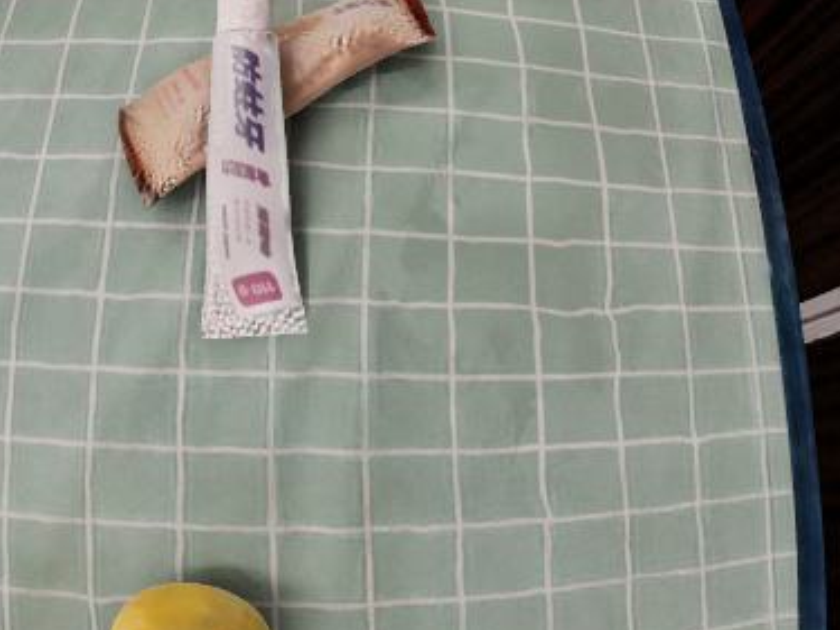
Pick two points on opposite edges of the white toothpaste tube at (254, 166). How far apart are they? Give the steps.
True size: about 15.5 cm
Endpoints: (254, 29), (254, 336)
Size in pixels = 336 - 29 = 307 px
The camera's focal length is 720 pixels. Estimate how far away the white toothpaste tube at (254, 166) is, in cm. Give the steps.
Distance = focal length * true size / size in pixels = 720 * 15.5 / 307 = 36.4 cm
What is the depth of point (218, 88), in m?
0.34
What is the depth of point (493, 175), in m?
0.42
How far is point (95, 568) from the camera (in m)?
0.30
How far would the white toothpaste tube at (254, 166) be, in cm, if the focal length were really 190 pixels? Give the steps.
Distance = focal length * true size / size in pixels = 190 * 15.5 / 307 = 9.6 cm
